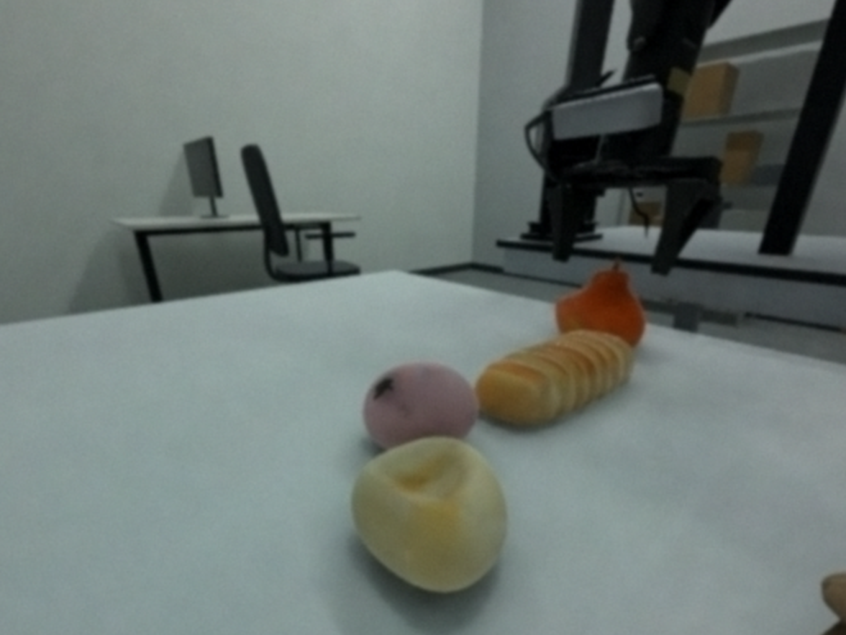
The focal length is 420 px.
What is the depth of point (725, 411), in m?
0.30
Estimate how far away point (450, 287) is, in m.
0.70
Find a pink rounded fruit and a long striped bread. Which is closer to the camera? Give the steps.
Pink rounded fruit: at (394, 401), depth ~ 23.6 cm
Long striped bread: at (584, 379), depth ~ 29.2 cm
Depths: 23.6 < 29.2
Closer to the camera: pink rounded fruit
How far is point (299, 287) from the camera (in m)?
0.70
